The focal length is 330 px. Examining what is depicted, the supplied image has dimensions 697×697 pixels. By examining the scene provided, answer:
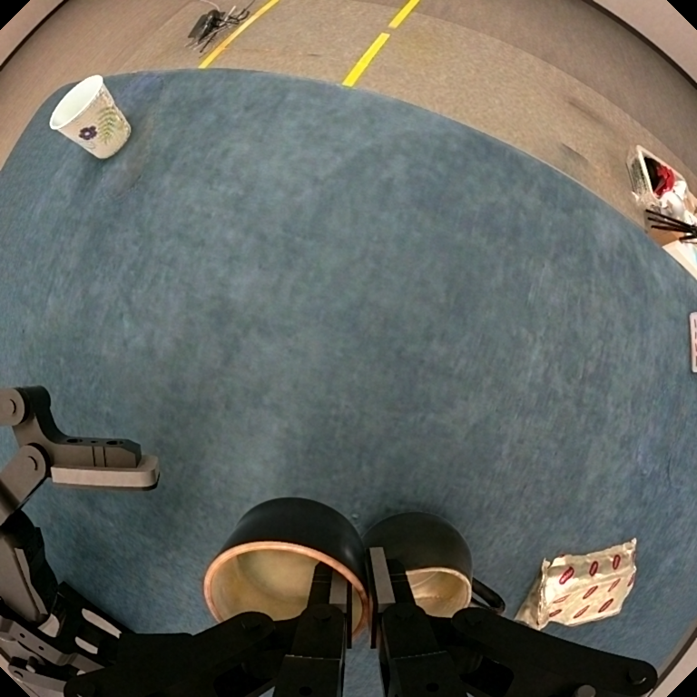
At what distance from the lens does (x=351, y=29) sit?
3.556 feet

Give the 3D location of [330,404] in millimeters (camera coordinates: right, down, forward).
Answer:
(-13, 40, 233)

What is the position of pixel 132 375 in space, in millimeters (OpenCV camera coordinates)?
(-183, 23, 234)

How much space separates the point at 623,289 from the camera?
239 mm

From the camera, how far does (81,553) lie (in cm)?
22.1

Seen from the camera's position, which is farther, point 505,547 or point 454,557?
point 505,547

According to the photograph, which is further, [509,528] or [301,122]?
[301,122]

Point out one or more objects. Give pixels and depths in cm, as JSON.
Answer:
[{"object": "white paper cup", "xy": [92, 116], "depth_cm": 18.6}]

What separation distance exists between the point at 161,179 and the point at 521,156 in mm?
348

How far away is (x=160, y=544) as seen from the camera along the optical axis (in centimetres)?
22.4

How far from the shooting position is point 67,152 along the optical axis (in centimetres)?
25.2

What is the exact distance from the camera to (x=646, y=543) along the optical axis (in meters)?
0.220

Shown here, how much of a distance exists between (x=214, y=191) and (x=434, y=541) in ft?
1.047

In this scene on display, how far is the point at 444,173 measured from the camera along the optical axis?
0.245 m

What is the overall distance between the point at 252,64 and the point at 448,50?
37.65 inches

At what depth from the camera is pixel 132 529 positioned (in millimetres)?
225

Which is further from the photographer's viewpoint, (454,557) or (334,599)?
(454,557)

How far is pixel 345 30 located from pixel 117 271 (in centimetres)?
176.4
